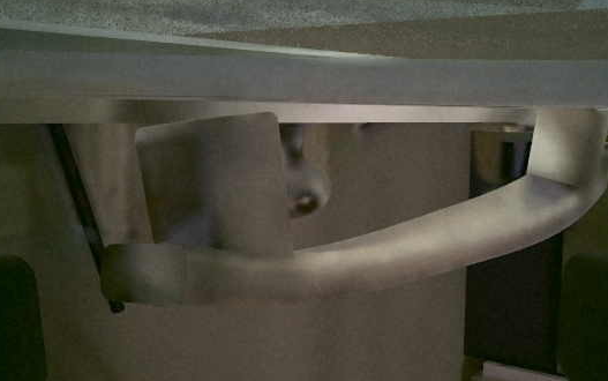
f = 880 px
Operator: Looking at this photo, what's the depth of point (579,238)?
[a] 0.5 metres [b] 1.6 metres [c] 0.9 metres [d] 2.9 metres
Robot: b
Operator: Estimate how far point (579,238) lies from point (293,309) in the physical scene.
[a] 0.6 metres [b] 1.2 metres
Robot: a
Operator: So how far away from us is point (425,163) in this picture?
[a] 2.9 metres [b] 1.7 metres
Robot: b
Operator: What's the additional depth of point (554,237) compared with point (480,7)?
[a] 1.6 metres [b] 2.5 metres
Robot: a
